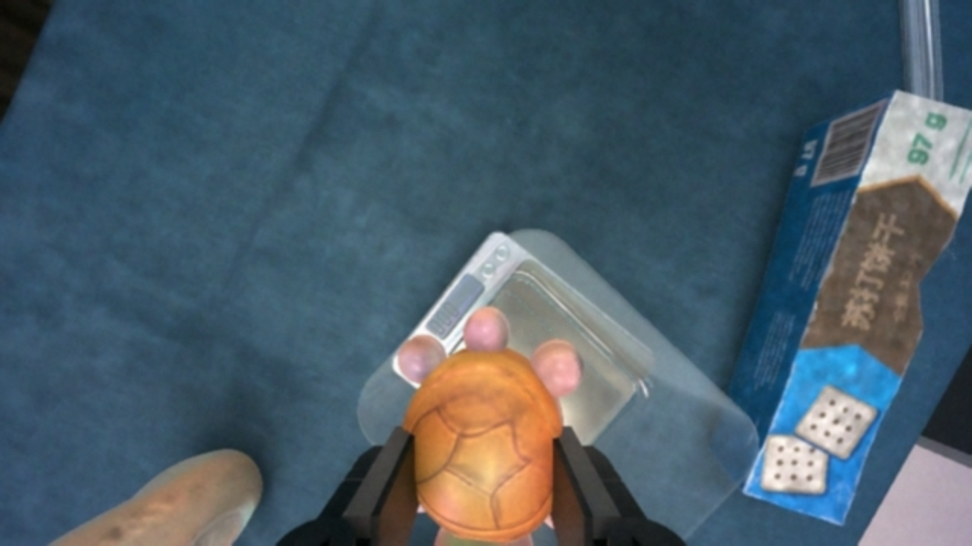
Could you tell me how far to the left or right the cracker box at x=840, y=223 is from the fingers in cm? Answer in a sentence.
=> It's 17.0 centimeters right.
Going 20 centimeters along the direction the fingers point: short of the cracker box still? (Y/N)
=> N
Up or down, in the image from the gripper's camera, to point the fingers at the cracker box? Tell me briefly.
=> Looks like up.
